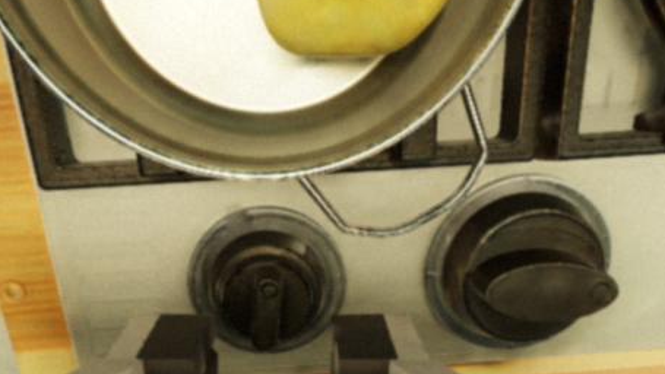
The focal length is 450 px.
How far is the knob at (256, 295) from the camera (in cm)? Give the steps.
Physical size ~ 3.5 cm
Opposite edges: (225, 327), (307, 245)
Apparent size = sqrt((307 - 225)**2 + (327 - 245)**2) = 116 px
Distance from the camera = focal length * physical size / apparent size = 450 * 3.5 / 116 = 13.6 cm
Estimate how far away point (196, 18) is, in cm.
10.2
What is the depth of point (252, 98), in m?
0.108
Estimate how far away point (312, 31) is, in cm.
8.3
